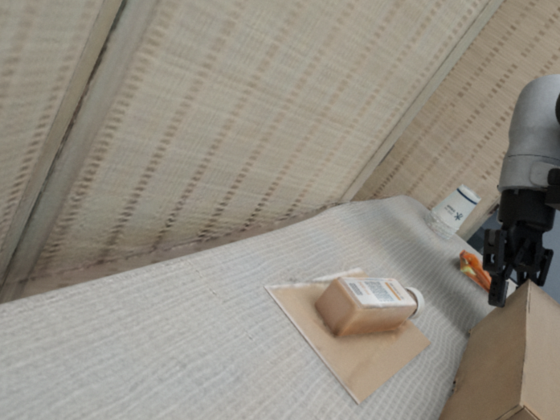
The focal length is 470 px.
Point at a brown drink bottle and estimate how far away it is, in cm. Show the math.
Pixel: (336, 304)
Opposite edges: (365, 277), (365, 333)
Size in the image = 333 − 277 = 56 px
Actual size ≈ 6.2 cm
Distance = focal length × actual size ÷ size in the image = 470 × 6.2 ÷ 56 = 52.0 cm
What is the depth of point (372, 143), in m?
0.764
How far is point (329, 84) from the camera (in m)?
0.631
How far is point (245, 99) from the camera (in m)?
0.579
